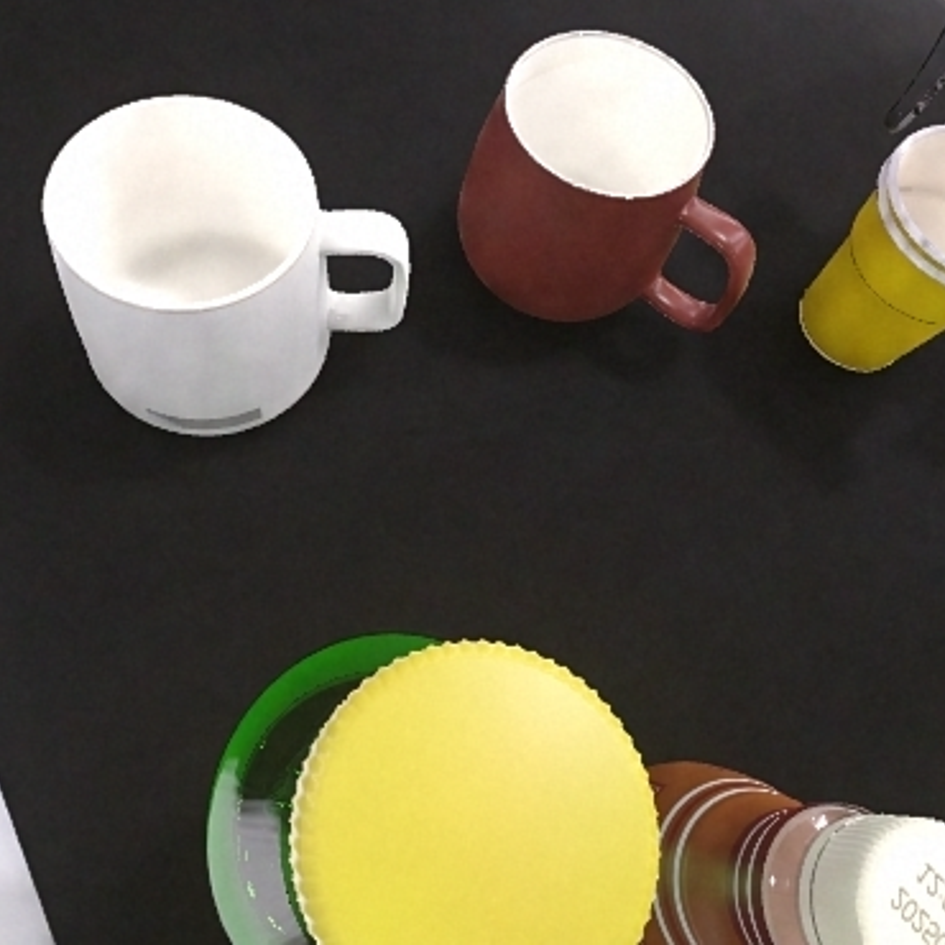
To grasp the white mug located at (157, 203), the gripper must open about 10 cm.
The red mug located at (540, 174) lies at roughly 30 cm from the camera.
